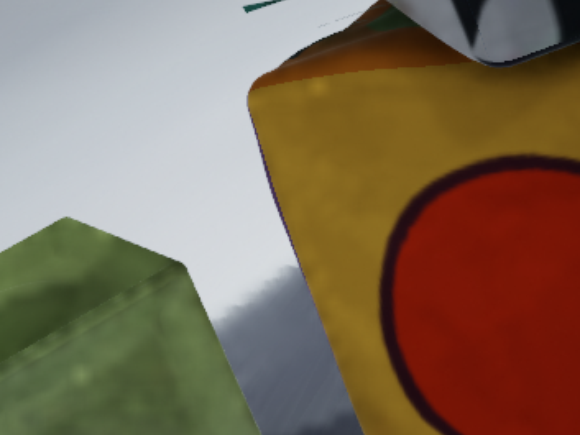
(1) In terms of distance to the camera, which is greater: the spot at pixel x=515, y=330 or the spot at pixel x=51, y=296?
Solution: the spot at pixel x=51, y=296
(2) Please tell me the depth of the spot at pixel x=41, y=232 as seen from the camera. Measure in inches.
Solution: 12.1 inches
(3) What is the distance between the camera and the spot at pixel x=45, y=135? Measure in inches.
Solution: 24.3 inches
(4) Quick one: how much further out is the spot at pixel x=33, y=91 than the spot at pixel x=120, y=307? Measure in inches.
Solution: 17.0 inches
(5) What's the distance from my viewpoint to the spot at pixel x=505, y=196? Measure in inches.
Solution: 8.5 inches
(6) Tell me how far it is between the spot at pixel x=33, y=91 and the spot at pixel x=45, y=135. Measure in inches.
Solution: 3.2 inches
